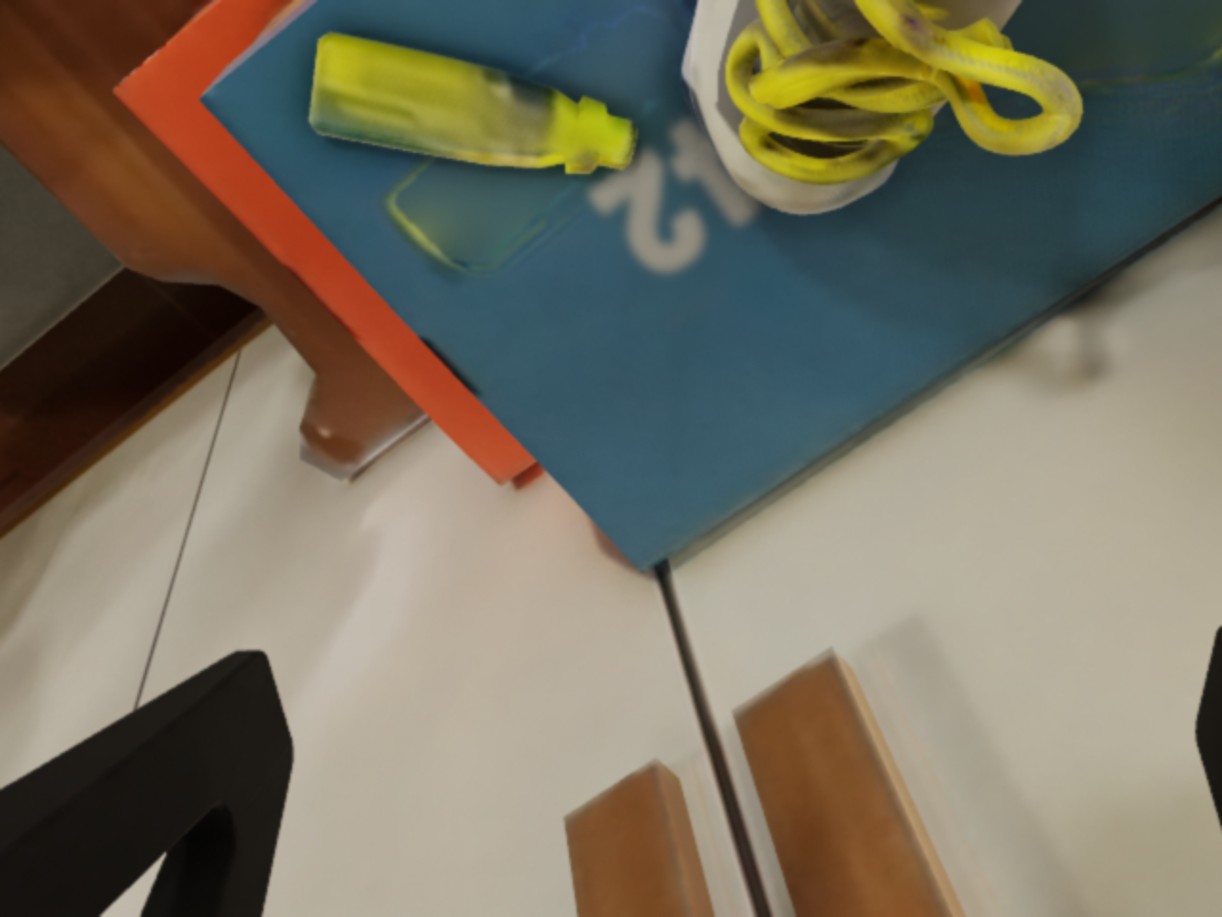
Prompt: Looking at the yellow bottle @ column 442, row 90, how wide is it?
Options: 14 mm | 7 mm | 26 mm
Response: 26 mm

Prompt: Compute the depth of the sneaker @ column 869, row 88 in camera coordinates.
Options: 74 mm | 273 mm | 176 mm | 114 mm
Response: 273 mm

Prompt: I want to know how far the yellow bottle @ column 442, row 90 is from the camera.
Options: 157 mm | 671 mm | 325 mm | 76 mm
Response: 325 mm

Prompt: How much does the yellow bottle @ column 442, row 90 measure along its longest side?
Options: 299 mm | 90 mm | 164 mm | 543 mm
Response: 90 mm

